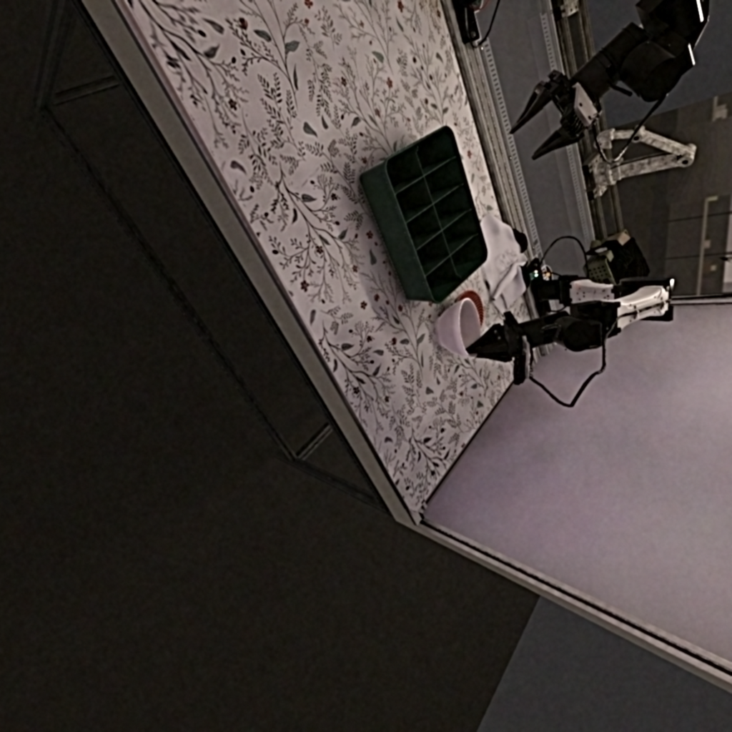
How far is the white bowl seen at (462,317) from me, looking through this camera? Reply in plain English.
903 millimeters from the camera.

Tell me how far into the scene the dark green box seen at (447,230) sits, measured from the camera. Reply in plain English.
Approximately 1047 millimeters.

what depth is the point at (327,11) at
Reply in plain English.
I'd say 780 millimeters.

